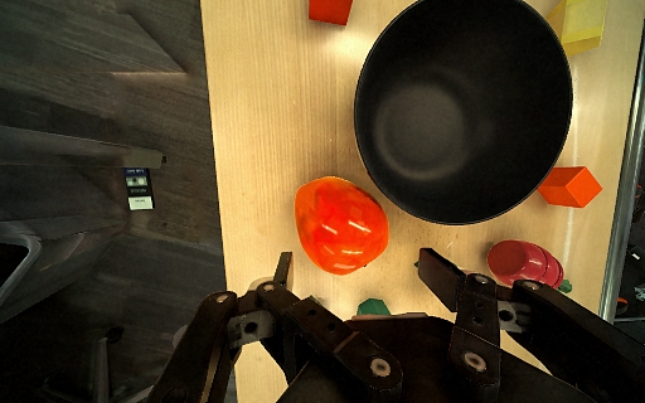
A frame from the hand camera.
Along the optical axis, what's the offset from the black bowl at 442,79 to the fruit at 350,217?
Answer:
Approx. -55 mm
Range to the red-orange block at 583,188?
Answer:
Approx. 213 mm
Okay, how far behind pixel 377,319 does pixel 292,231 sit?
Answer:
Approx. 150 mm
